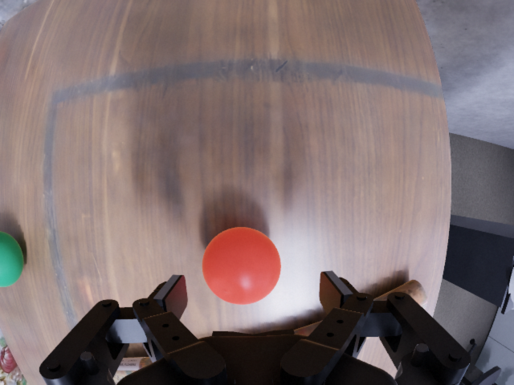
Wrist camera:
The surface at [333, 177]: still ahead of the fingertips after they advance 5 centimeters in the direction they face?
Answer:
yes
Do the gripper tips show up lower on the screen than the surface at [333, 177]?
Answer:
yes
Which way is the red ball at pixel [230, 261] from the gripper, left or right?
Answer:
left
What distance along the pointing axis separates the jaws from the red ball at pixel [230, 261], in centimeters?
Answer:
0.9 centimeters
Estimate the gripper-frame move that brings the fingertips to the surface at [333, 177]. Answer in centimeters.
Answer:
7.6 centimeters to the right, 7.1 centimeters up and 7.0 centimeters forward
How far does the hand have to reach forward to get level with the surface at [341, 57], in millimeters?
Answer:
70 millimeters
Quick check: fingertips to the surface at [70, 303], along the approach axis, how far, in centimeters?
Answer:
6.4 centimeters
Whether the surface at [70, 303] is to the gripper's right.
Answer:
no
